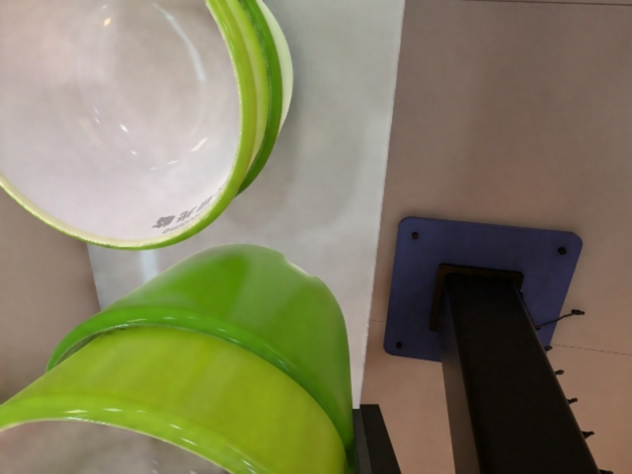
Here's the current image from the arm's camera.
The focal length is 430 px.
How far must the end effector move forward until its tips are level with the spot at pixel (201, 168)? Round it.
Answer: About 6 cm.
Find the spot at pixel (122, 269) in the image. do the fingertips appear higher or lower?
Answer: Lower.
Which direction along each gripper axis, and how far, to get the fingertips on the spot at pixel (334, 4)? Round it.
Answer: 0 cm to the right, 17 cm up, 9 cm forward.
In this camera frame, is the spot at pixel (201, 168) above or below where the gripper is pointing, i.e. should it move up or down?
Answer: Up.
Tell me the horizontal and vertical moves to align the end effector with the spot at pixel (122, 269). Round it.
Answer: 14 cm to the left, 2 cm up.
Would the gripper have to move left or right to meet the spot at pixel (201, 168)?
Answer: Left.
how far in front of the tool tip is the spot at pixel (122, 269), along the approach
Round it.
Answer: About 15 cm.
